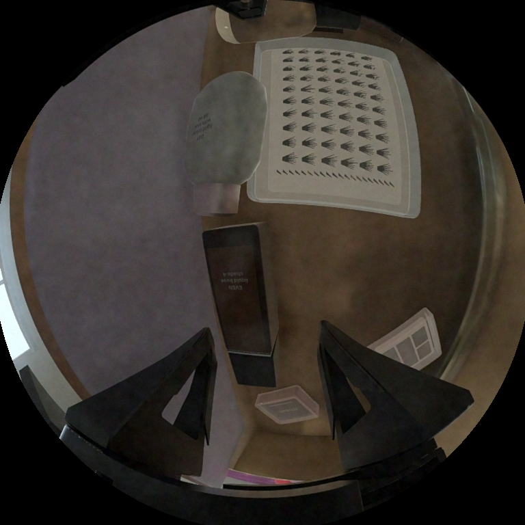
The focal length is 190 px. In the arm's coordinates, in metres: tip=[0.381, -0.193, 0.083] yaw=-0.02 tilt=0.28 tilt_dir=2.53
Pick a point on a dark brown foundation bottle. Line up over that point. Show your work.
Dark brown foundation bottle: at (251, 322)
Spot straight below the gripper: (266, 329)
Gap right in the image ≈ -0.009 m
Gap up in the image ≈ 0.004 m
Image right, in the arm's axes = (cos(yaw), sin(yaw)) = (cos(-0.02), sin(-0.02)) = (1.000, -0.020)
Image up, in the arm's axes = (-sin(yaw), cos(yaw)) = (0.020, 1.000)
Move = gap right · image right + gap up · image up = -0.009 · (1.000, -0.020) + 0.004 · (0.020, 1.000) = (-0.009, 0.004) m
Goal = tip + move = (0.381, -0.193) + (-0.009, 0.004) = (0.372, -0.189) m
Length of the move = √((-0.009)² + 0.004²) = 0.010 m
Lined up already (within 0.02 m)? 0.010 < 0.02, so yes
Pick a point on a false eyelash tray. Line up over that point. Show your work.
False eyelash tray: at (348, 117)
Spot straight below the gripper: (266, 329)
Gap right in the image ≈ 0.052 m
Gap up in the image ≈ 0.118 m
Image right, in the arm's axes = (cos(yaw), sin(yaw)) = (cos(-0.02), sin(-0.02)) = (1.000, -0.020)
Image up, in the arm's axes = (-sin(yaw), cos(yaw)) = (0.020, 1.000)
Move = gap right · image right + gap up · image up = 0.052 · (1.000, -0.020) + 0.118 · (0.020, 1.000) = (0.054, 0.117) m
Goal = tip + move = (0.381, -0.193) + (0.054, 0.117) = (0.435, -0.076) m
Length of the move = √(0.054² + 0.117²) = 0.129 m
Lined up already (within 0.02 m)? 0.129 ≥ 0.02, so no
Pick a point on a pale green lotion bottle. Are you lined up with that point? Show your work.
Pale green lotion bottle: at (214, 155)
Spot straight below the gripper: (266, 329)
Gap right in the image ≈ -0.017 m
Gap up in the image ≈ 0.092 m
Image right, in the arm's axes = (cos(yaw), sin(yaw)) = (cos(-0.02), sin(-0.02)) = (1.000, -0.020)
Image up, in the arm's axes = (-sin(yaw), cos(yaw)) = (0.020, 1.000)
Move = gap right · image right + gap up · image up = -0.017 · (1.000, -0.020) + 0.092 · (0.020, 1.000) = (-0.015, 0.092) m
Goal = tip + move = (0.381, -0.193) + (-0.015, 0.092) = (0.366, -0.101) m
Length of the move = √((-0.015)² + 0.092²) = 0.093 m
Lined up (within 0.02 m)? 0.093 ≥ 0.02, so no
